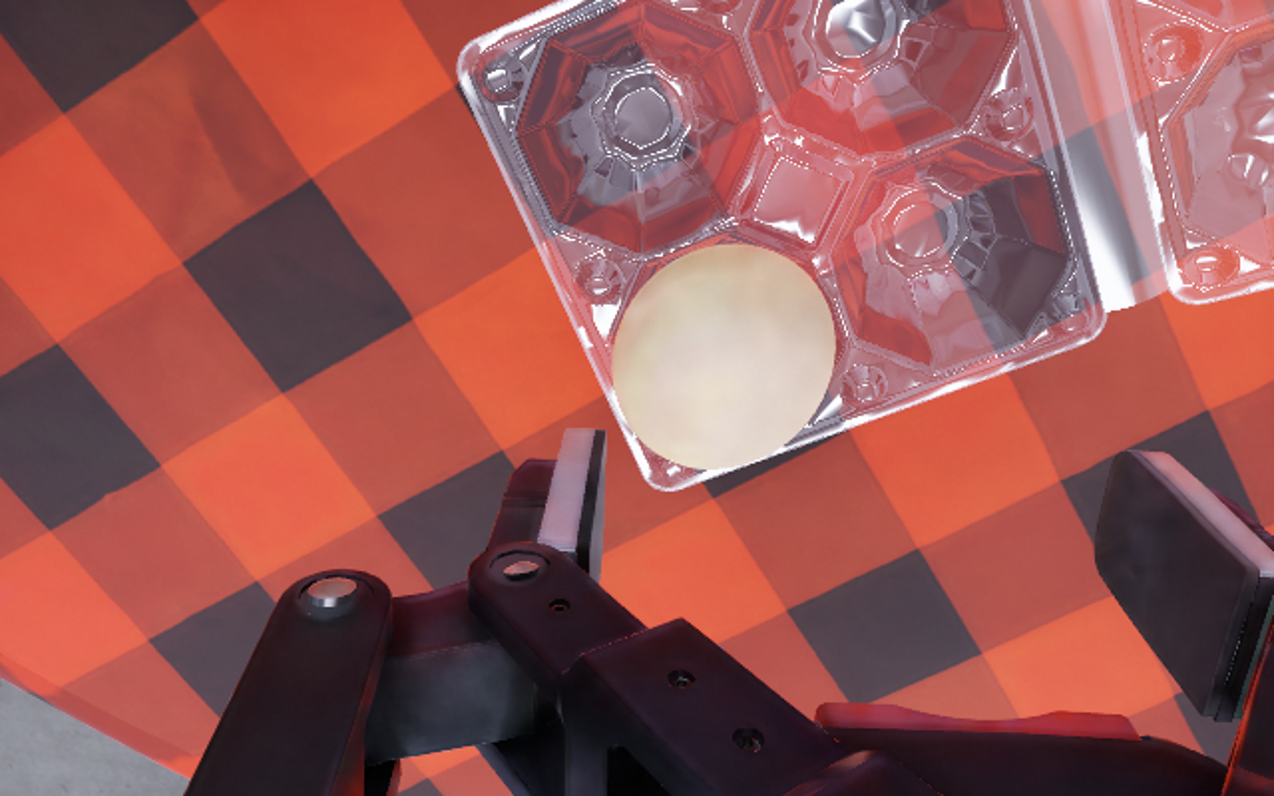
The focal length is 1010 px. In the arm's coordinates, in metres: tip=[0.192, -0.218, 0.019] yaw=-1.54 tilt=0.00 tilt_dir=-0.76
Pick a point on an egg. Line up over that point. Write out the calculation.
Egg: at (701, 395)
Spot straight below the gripper: (815, 397)
Offset right in the image ≈ -0.023 m
Offset up in the image ≈ 0.005 m
Image right, in the arm's axes = (cos(yaw), sin(yaw)) = (cos(-1.54), sin(-1.54)) = (0.031, -1.000)
Image up, in the arm's axes = (-sin(yaw), cos(yaw)) = (1.000, 0.031)
Move = offset right × image right + offset up × image up = -0.023 × (0.031, -1.000) + 0.005 × (1.000, 0.031) = (0.004, 0.023) m
Target = tip + move = (0.192, -0.218) + (0.004, 0.023) = (0.196, -0.195) m
Distance to move = √(0.004² + 0.023²) = 0.023 m
Already lined up (within 0.02 m)? 0.023 ≥ 0.02, so no
